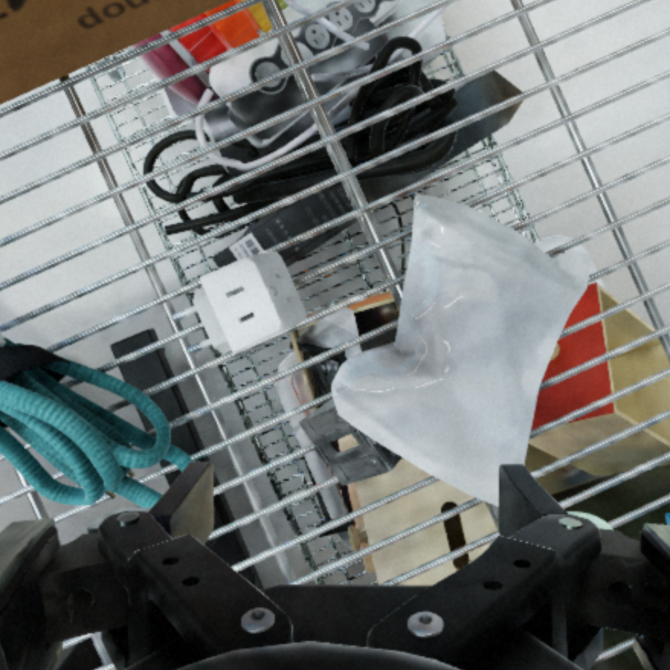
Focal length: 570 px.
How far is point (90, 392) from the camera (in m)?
0.985
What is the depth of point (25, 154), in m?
0.980
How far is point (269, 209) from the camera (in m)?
0.291
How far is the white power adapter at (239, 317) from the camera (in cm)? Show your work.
True size ≈ 3.8 cm
Opposite edges: (218, 268), (252, 346)
Size in pixels = sqrt((252 - 218)^2 + (346 - 268)^2) = 85 px
Distance = focal length * true size / size in pixels = 570 * 3.8 / 85 = 25.5 cm
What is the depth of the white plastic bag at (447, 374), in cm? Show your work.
True size ≈ 12.0 cm
Opposite edges: (412, 462), (508, 226)
Size in pixels = sqrt((508 - 412)^2 + (462 - 226)^2) = 255 px
Distance = focal length * true size / size in pixels = 570 * 12.0 / 255 = 26.8 cm
